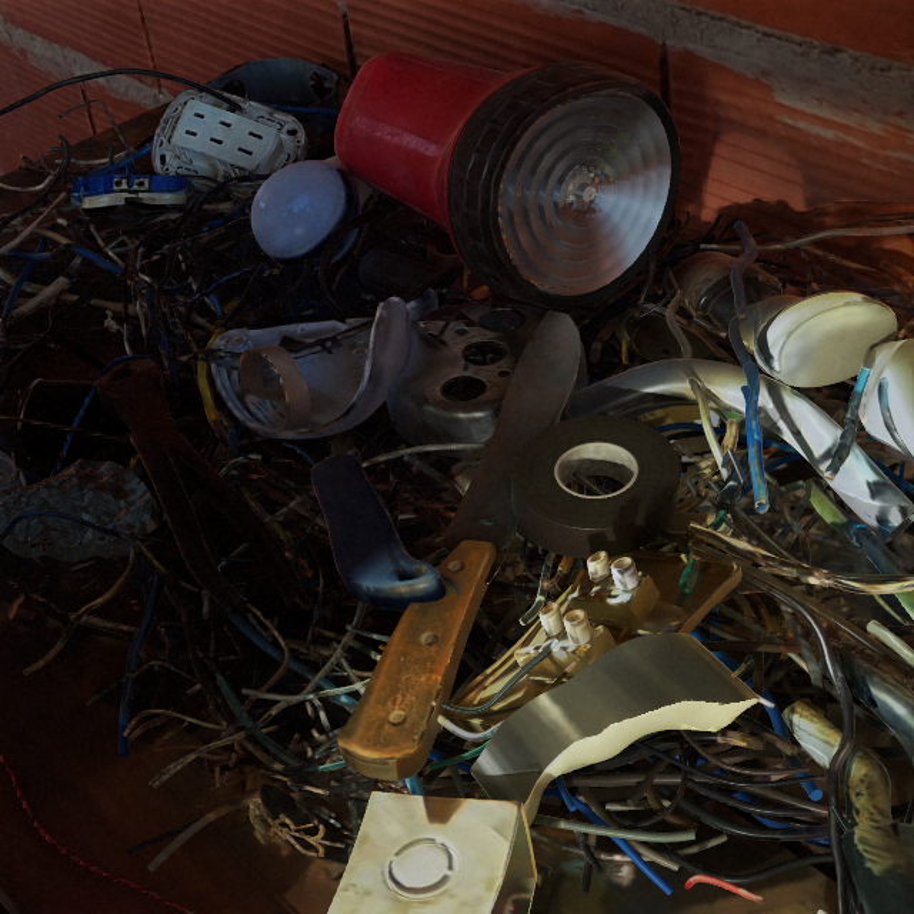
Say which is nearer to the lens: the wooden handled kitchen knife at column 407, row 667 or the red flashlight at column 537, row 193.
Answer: the wooden handled kitchen knife
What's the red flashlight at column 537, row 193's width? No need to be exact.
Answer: 11 centimetres
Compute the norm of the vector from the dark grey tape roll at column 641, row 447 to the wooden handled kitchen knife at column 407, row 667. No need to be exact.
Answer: 15 centimetres
